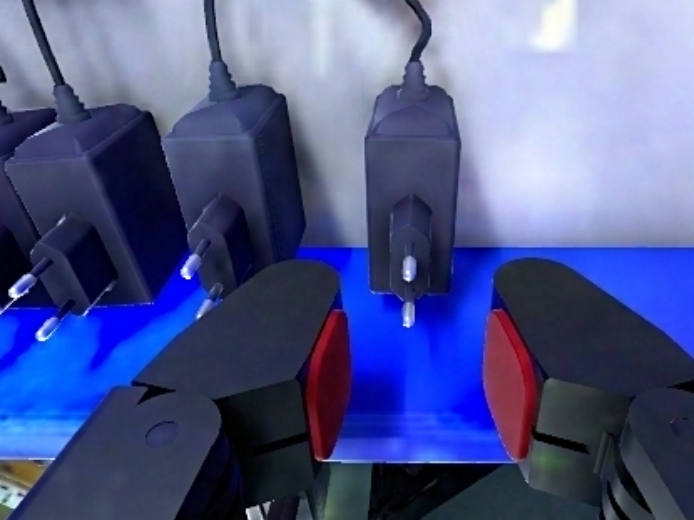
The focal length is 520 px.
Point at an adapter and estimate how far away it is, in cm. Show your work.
Location: (408, 121)
Opposite edges: (413, 61), (413, 322)
Apparent size = 322 − 61 = 261 px
True size ≈ 9.1 cm
Depth = focal length × true size ÷ apparent size = 520 × 9.1 ÷ 261 = 18.1 cm
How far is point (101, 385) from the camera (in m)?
0.187
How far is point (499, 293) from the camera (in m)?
0.138
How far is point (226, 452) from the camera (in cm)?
10.2
